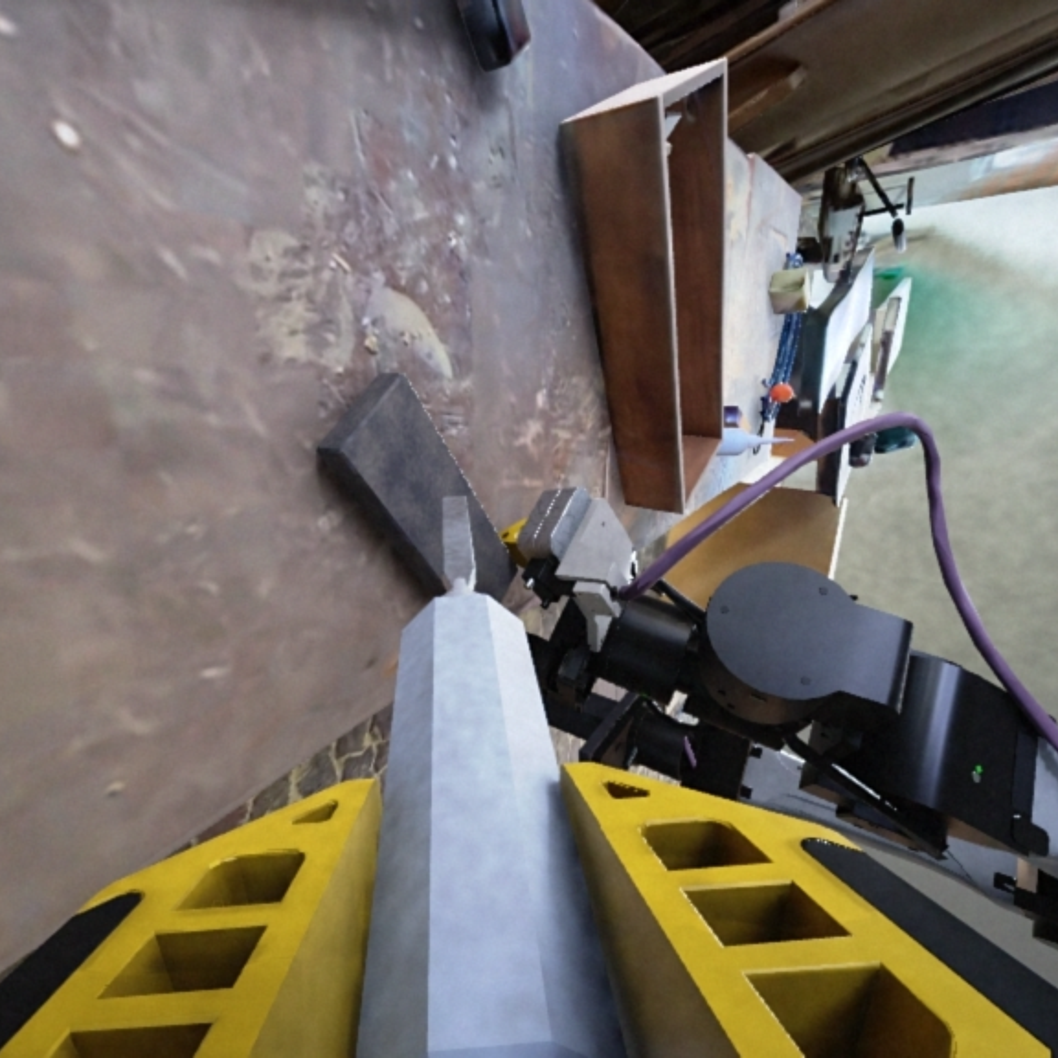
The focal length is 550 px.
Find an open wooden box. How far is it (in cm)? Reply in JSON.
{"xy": [651, 206], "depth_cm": 38.1}
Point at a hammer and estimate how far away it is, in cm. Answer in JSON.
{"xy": [487, 26], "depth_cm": 29.6}
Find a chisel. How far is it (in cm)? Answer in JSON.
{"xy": [471, 765], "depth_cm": 8.4}
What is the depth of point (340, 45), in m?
0.25
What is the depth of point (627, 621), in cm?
30.8
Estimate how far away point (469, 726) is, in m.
0.09
